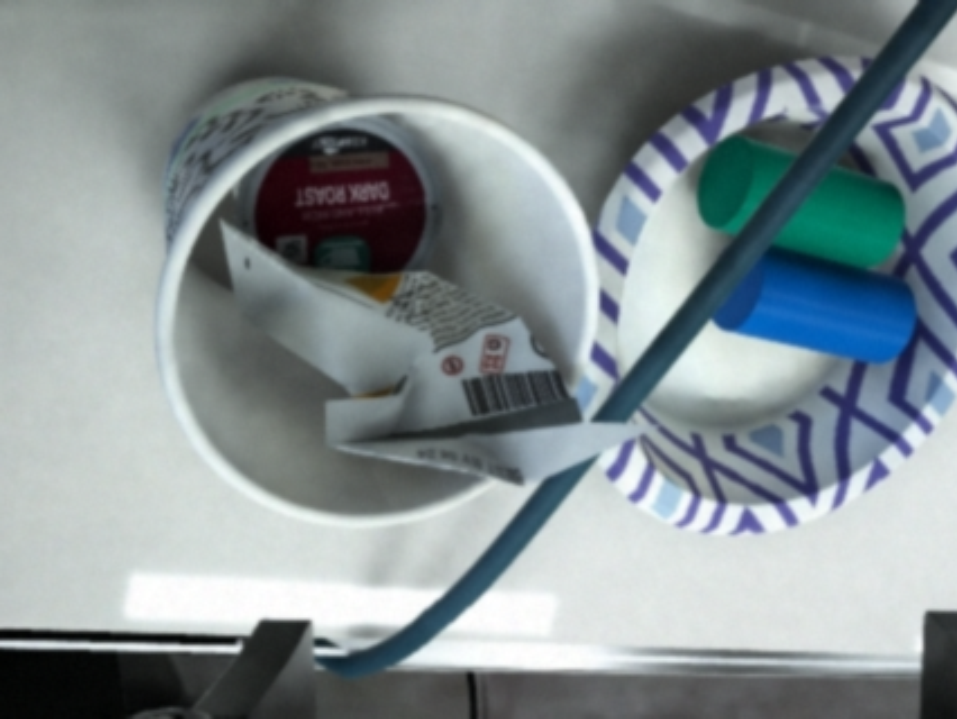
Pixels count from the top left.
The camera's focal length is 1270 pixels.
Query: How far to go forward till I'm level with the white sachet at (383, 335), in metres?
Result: 0.089 m.
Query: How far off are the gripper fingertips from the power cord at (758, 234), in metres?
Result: 0.144 m.
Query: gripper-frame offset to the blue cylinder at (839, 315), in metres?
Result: Right 0.075 m, up 0.035 m and forward 0.206 m.
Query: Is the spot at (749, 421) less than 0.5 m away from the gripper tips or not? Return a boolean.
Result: True
